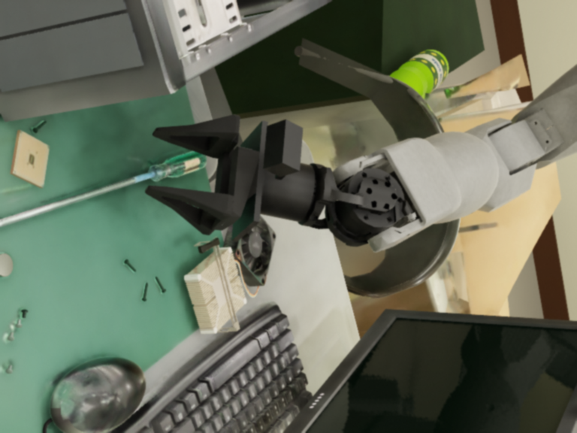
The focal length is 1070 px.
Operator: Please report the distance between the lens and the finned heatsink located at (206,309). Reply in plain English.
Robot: The finned heatsink located at (206,309) lies at roughly 113.4 centimeters from the camera.
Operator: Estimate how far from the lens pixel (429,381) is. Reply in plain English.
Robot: The range from the camera to pixel (429,381) is 120.0 centimeters.
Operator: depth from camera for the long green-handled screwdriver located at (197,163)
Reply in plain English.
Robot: The range from the camera to the long green-handled screwdriver located at (197,163) is 114.6 centimeters.
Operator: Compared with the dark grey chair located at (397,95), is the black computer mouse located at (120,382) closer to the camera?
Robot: Yes
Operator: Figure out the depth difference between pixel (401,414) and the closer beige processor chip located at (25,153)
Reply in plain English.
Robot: Measured from the camera, pixel (401,414) sits behind the beige processor chip located at (25,153) by 19.9 centimeters.
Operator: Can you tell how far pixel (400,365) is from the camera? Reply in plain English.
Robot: The distance from the camera to pixel (400,365) comes out to 124.5 centimeters.
